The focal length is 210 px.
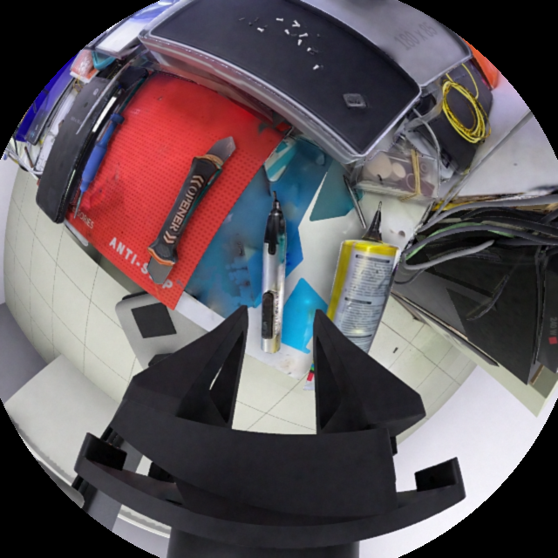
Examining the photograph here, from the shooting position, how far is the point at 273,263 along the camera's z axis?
15.3 cm

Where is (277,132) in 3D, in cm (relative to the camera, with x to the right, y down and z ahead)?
(-0.1, -11.8, 14.1)

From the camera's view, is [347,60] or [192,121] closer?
[347,60]

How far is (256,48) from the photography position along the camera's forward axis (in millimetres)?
73

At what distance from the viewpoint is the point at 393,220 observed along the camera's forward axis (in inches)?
6.44

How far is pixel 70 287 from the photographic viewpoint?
929 millimetres

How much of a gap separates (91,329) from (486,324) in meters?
1.794

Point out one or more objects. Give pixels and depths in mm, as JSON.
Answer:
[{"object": "black phone", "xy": [57, 198], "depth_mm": 120}, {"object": "clear small parts box", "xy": [391, 179], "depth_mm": 134}]

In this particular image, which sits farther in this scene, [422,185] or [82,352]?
[82,352]

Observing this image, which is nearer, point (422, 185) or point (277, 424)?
point (422, 185)

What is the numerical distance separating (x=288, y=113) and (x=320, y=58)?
0.053 meters

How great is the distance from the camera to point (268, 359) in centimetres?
19.4

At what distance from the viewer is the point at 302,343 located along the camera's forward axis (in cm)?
19.0

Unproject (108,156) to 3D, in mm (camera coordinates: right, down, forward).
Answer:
(-171, -123, 134)

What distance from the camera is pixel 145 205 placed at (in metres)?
0.151

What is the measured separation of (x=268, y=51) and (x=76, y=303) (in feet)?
5.548

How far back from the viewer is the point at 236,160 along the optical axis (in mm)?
146

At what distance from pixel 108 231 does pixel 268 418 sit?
56.91 inches
